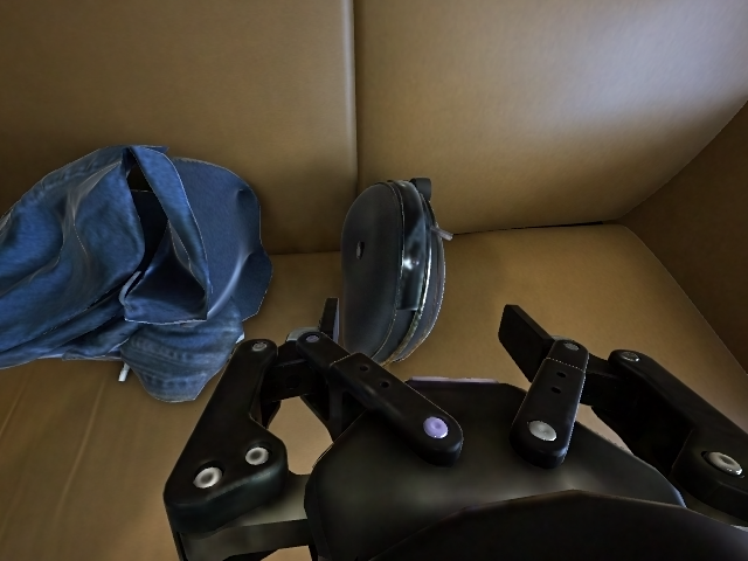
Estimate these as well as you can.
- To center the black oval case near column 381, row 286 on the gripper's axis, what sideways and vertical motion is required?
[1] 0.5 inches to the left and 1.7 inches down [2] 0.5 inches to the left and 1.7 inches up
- 1
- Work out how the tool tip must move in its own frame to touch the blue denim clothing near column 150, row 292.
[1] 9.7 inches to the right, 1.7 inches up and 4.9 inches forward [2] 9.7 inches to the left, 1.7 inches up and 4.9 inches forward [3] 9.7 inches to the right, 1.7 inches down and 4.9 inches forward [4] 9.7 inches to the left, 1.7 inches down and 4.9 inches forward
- 4
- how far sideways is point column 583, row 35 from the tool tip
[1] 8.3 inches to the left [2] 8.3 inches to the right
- 2
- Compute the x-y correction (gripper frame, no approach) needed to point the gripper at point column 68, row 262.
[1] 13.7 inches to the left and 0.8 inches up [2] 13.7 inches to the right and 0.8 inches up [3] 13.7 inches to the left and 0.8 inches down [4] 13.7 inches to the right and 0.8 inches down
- 3
